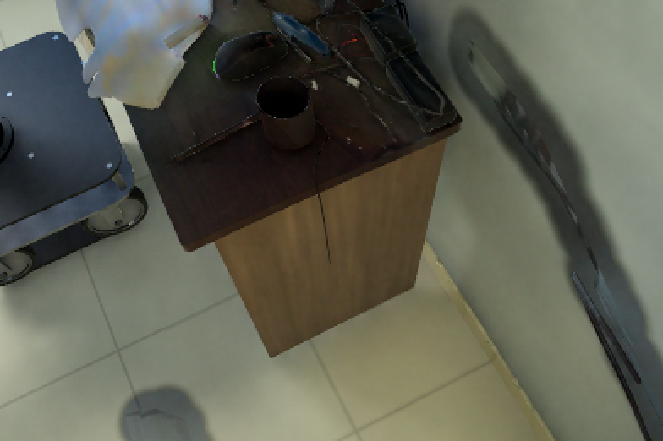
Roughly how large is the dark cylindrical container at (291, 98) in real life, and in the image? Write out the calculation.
Actual span: about 10.8 cm
Edge pixels: (276, 76), (298, 148)
Span in the image = sqrt((298 - 276)^2 + (148 - 76)^2) = 75 px
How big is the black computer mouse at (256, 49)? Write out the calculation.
Actual span: about 12.1 cm
Edge pixels: (214, 70), (282, 37)
Span in the image = sqrt((282 - 214)^2 + (70 - 37)^2) = 76 px
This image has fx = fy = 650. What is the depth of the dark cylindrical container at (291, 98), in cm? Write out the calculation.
Distance = focal length * actual span / span in the image = 650 * 10.8 / 75 = 93.6 cm
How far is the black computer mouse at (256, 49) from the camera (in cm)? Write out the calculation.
Distance = focal length * actual span / span in the image = 650 * 12.1 / 76 = 103.5 cm
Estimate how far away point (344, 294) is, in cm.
147.3
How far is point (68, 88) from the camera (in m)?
1.55
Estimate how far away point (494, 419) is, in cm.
152.5
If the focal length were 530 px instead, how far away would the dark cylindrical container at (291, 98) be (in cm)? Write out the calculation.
Distance = focal length * actual span / span in the image = 530 * 10.8 / 75 = 76.3 cm
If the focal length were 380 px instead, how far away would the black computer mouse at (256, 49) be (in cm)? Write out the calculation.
Distance = focal length * actual span / span in the image = 380 * 12.1 / 76 = 60.5 cm
